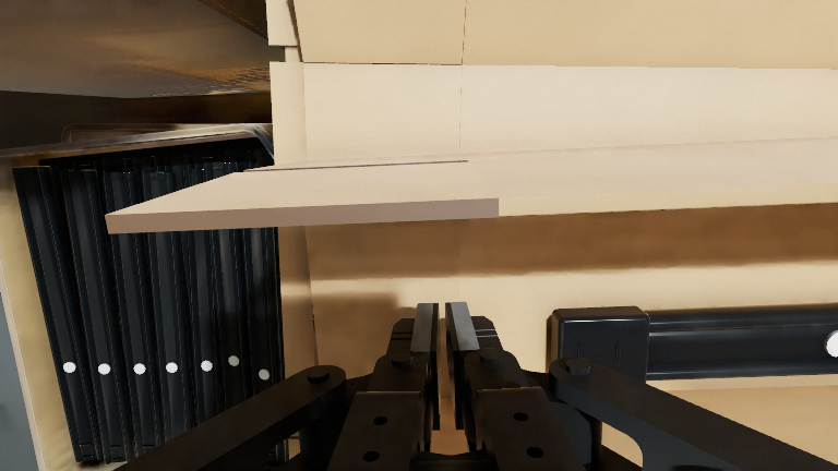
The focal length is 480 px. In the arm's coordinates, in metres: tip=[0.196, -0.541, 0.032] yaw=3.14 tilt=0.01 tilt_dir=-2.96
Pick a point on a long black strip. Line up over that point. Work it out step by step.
Long black strip: at (84, 198)
Going straight down, the gripper lands at: (440, 298)
Error right in the image ~ -0.302 m
Error up in the image ~ 0.018 m
Image right, in the arm's axes = (cos(yaw), sin(yaw)) = (cos(3.14), sin(3.14)) = (-1.000, 0.002)
Image up, in the arm's axes = (-sin(yaw), cos(yaw)) = (-0.002, -1.000)
Move = error right * image right + error up * image up = -0.302 * (-1.000, 0.002) + 0.018 * (-0.002, -1.000) = (0.302, -0.019) m
Target = tip + move = (0.196, -0.541) + (0.302, -0.019) = (0.498, -0.560) m
Distance to move = sqrt(0.302**2 + (-0.019)**2) = 0.303 m
Already lined up (within 0.02 m)? 0.303 >= 0.02, so no
